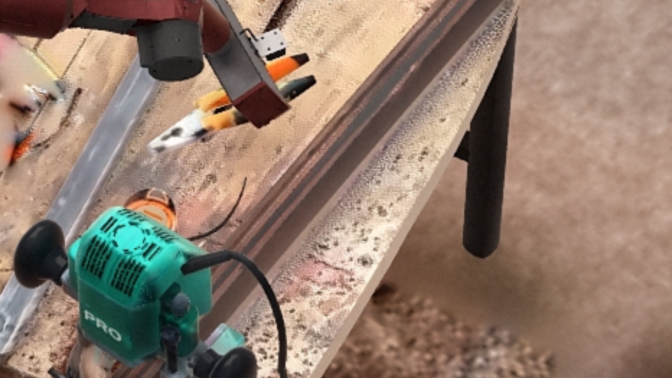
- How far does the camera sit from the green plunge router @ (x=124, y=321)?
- 4.15 m
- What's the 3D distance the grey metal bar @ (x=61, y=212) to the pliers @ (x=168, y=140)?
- 0.15 m
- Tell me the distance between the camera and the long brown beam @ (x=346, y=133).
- 4.53 m
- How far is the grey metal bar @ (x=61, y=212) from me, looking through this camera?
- 4.51 m
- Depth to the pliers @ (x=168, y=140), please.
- 4.55 m
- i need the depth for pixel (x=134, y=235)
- 4.12 m
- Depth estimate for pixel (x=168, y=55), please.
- 4.25 m
